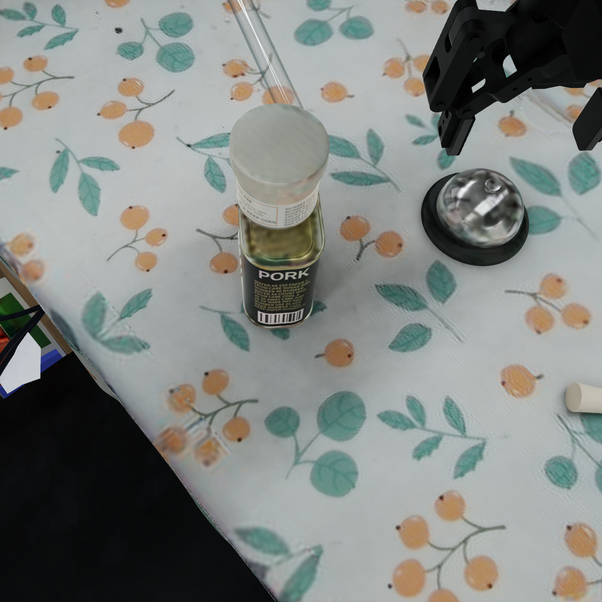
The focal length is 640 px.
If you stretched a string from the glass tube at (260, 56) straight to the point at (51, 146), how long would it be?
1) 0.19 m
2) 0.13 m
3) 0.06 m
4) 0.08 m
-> 1
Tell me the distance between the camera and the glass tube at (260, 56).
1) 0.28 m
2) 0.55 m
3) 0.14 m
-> 2
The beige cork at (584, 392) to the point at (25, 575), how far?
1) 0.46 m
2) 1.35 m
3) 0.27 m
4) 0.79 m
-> 4
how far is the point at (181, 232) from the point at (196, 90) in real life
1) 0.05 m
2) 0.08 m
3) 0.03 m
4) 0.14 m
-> 4
